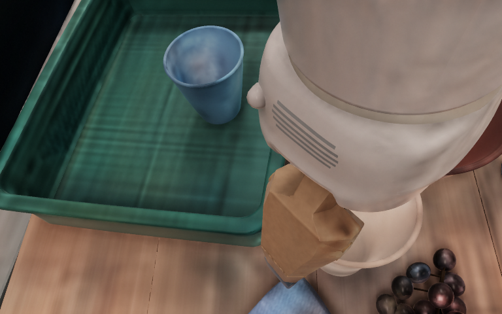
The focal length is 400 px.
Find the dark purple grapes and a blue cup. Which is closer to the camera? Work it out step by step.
Dark purple grapes: at (438, 294), depth ≈ 30.7 cm
Blue cup: at (215, 73), depth ≈ 44.7 cm
Compare the depths: 30.7 < 44.7
Closer: dark purple grapes
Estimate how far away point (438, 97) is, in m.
0.107
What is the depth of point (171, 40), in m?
0.523
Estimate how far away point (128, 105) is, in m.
0.477
